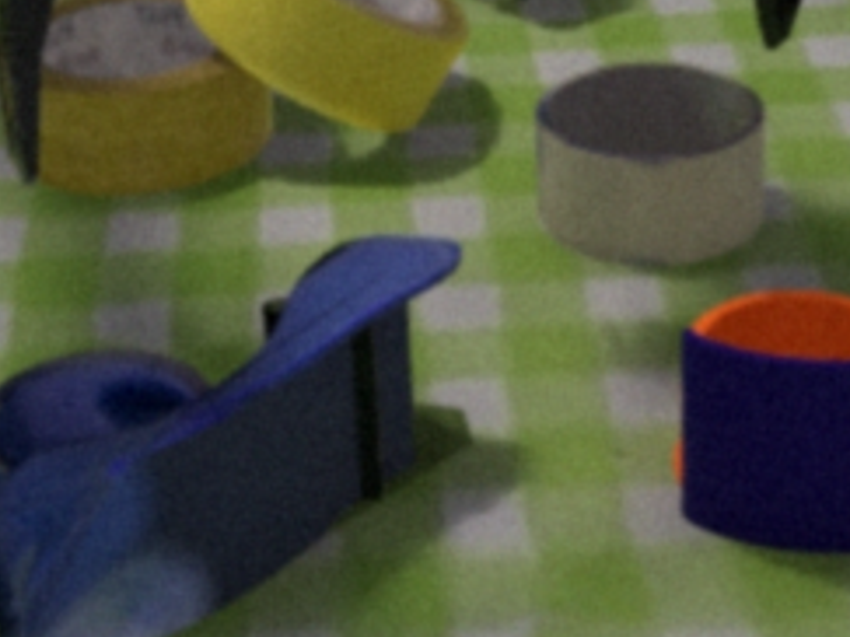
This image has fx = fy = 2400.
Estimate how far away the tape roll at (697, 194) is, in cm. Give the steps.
Physical size ~ 8.4 cm
Edges: (535, 164), (765, 164)
Apparent size = 765 - 535 = 230 px
Depth = focal length * physical size / apparent size = 2400 * 8.4 / 230 = 87.7 cm
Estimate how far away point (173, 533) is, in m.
0.670
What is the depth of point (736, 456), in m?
0.700
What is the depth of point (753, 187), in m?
0.873
